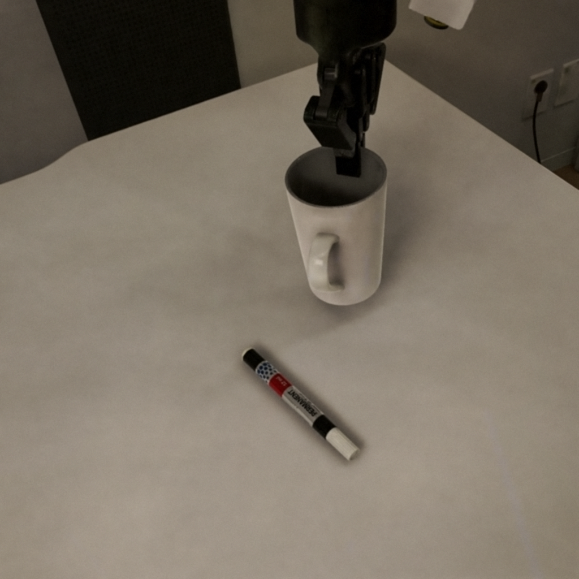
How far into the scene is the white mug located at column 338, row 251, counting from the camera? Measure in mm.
532 mm.
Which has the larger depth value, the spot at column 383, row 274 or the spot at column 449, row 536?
The spot at column 383, row 274.
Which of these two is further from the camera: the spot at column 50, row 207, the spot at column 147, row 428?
The spot at column 50, row 207.
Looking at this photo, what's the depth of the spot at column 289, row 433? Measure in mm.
542 mm.
